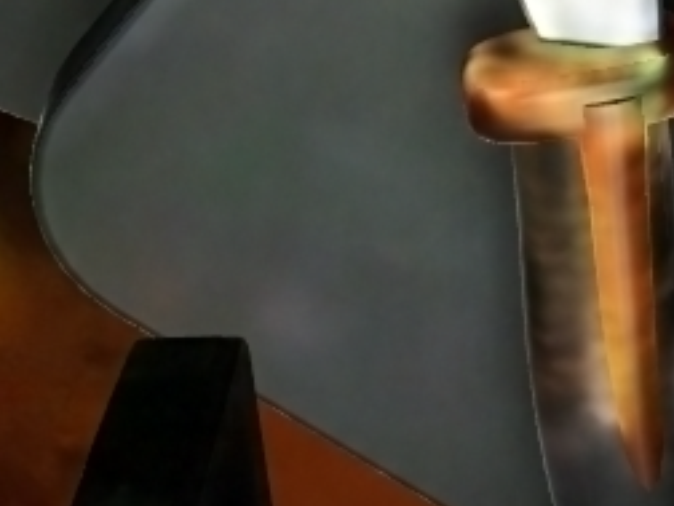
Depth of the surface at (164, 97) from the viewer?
18.6 cm
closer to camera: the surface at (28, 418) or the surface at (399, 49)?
the surface at (399, 49)
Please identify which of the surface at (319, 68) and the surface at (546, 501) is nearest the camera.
the surface at (319, 68)
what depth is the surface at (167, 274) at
19.9 cm
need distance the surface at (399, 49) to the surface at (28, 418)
101.4 cm
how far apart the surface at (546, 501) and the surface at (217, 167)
6.9 cm
